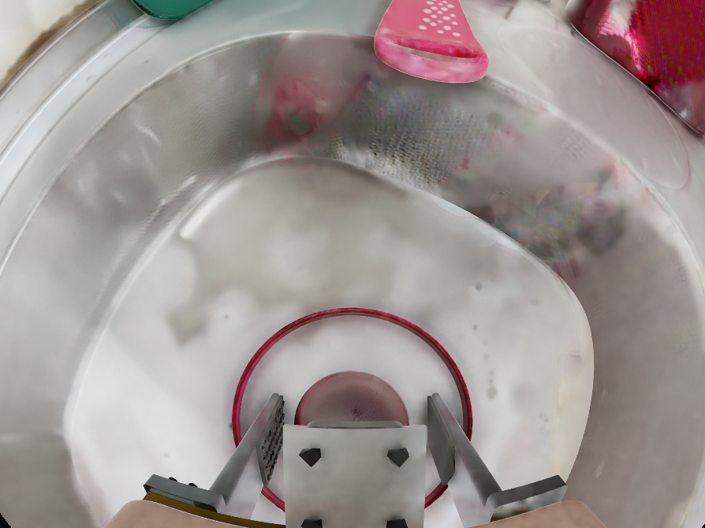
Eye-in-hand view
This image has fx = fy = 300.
approach-axis distance from the jaw tips to the spot at pixel [552, 267]: 26 millimetres.
side shift to align with the spot at pixel [552, 267]: Right 131 millimetres.
sideways alignment to the spot at pixel [174, 155]: Left 111 millimetres.
tool tip to the spot at pixel [557, 246] along axis: 13 millimetres.
the spot at pixel [557, 246] horizontal side vs hand: Right.
gripper-frame vertical shift to the spot at pixel [557, 246]: Up 92 millimetres.
forward reach from the jaw tips to the spot at pixel [174, 155]: 12 millimetres.
